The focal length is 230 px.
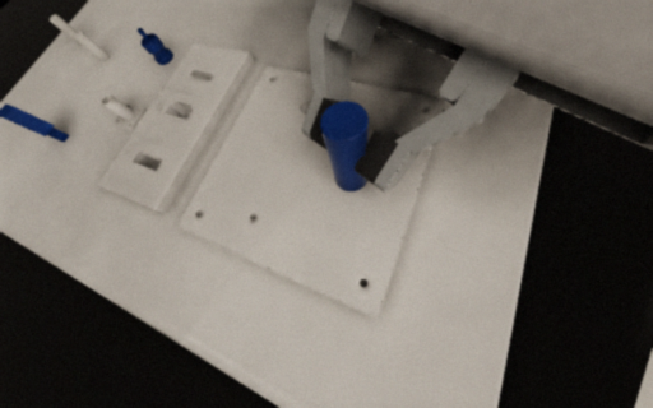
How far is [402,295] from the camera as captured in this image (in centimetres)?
9.9

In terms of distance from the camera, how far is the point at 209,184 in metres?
0.12

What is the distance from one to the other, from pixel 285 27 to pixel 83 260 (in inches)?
7.67

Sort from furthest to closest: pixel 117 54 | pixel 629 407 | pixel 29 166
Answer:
pixel 117 54 → pixel 29 166 → pixel 629 407

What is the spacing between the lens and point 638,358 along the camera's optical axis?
86 mm

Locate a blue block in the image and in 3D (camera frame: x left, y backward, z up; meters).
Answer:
(32, 120), at (0.189, -0.148, 0.054)

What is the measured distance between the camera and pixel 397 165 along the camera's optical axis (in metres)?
0.08

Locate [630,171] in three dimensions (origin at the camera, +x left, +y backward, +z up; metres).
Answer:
(-0.140, -0.105, 0.015)

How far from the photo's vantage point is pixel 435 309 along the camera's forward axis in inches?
3.77

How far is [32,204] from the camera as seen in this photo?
0.15m

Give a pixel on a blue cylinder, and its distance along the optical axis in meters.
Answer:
(348, 125), 0.072 meters

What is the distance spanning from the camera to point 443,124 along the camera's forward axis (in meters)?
0.07

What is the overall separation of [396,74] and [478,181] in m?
0.08

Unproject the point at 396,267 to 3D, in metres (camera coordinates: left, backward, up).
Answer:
(-0.031, -0.103, -0.028)

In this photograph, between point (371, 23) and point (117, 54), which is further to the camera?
point (117, 54)

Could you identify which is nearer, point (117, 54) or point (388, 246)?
point (388, 246)

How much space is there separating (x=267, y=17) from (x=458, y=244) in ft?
0.65

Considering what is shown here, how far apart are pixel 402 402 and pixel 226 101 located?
0.18 m

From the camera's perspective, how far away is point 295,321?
0.338 feet
